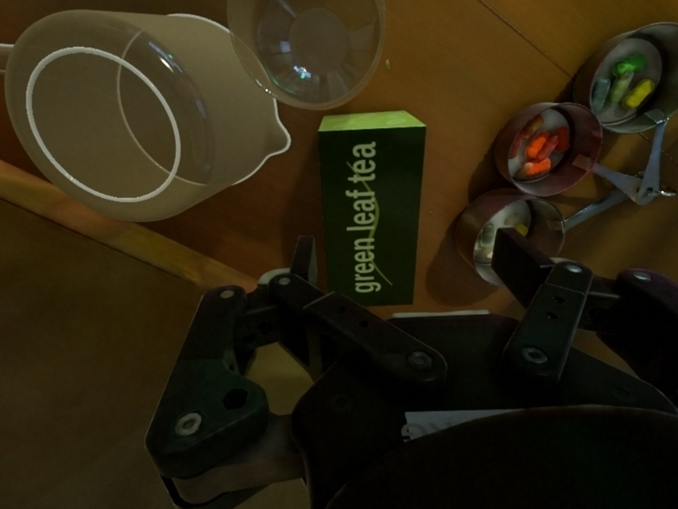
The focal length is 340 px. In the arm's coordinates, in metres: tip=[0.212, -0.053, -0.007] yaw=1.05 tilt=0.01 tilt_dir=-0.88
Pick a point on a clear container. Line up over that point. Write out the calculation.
Clear container: pixel (137, 128)
Where the gripper would land: (385, 198)
Offset right in the picture ≈ -0.130 m
Offset up in the picture ≈ 0.057 m
Picture right, in the arm's axes = (cos(yaw), sin(yaw)) = (cos(1.05), sin(1.05)) = (0.498, 0.867)
Picture up, in the arm's axes = (-sin(yaw), cos(yaw)) = (-0.867, 0.498)
Move = offset right × picture right + offset up × picture up = -0.130 × (0.498, 0.867) + 0.057 × (-0.867, 0.498) = (-0.114, -0.084) m
New position = tip + move = (0.212, -0.053) + (-0.114, -0.084) = (0.098, -0.137) m
Length of the move = √((-0.114)² + (-0.084)²) = 0.142 m
Lined up before the move (within 0.02 m)? 0.142 ≥ 0.02, so no
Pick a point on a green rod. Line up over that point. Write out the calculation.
Green rod: pixel (617, 67)
Where the gripper would land: (385, 198)
Offset right in the picture ≈ 0.183 m
Offset up in the picture ≈ 0.073 m
Picture right, in the arm's axes = (cos(yaw), sin(yaw)) = (cos(1.05), sin(1.05)) = (0.498, 0.867)
Picture up, in the arm's axes = (-sin(yaw), cos(yaw)) = (-0.867, 0.498)
Move = offset right × picture right + offset up × picture up = 0.183 × (0.498, 0.867) + 0.073 × (-0.867, 0.498) = (0.028, 0.195) m
New position = tip + move = (0.212, -0.053) + (0.028, 0.195) = (0.240, 0.142) m
Length of the move = √(0.028² + 0.195²) = 0.197 m
Lined up before the move (within 0.02 m)? 0.197 ≥ 0.02, so no
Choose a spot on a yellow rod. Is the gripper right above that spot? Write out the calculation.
Yellow rod: pixel (628, 104)
Where the gripper would land: (385, 198)
Offset right in the picture ≈ 0.199 m
Offset up in the picture ≈ 0.046 m
Picture right, in the arm's axes = (cos(yaw), sin(yaw)) = (cos(1.05), sin(1.05)) = (0.498, 0.867)
Picture up, in the arm's axes = (-sin(yaw), cos(yaw)) = (-0.867, 0.498)
Move = offset right × picture right + offset up × picture up = 0.199 × (0.498, 0.867) + 0.046 × (-0.867, 0.498) = (0.059, 0.195) m
New position = tip + move = (0.212, -0.053) + (0.059, 0.195) = (0.271, 0.142) m
Length of the move = √(0.059² + 0.195²) = 0.204 m
Lined up (within 0.02 m)? 0.204 ≥ 0.02, so no
